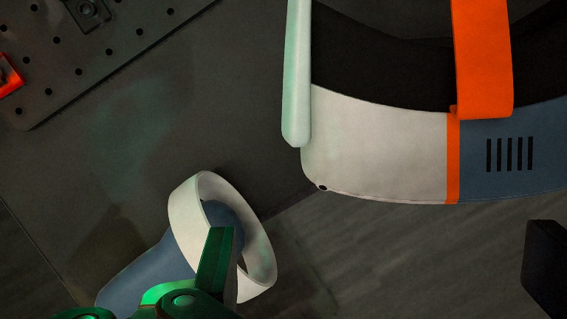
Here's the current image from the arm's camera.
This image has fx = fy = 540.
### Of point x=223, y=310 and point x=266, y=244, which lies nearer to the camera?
point x=223, y=310

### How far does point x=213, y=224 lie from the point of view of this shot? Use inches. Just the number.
14.7

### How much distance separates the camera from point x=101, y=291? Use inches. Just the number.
15.3

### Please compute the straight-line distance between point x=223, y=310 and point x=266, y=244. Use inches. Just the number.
11.4

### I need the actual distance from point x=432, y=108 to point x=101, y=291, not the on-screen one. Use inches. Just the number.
10.6

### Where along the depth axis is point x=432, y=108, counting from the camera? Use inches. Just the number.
10.0

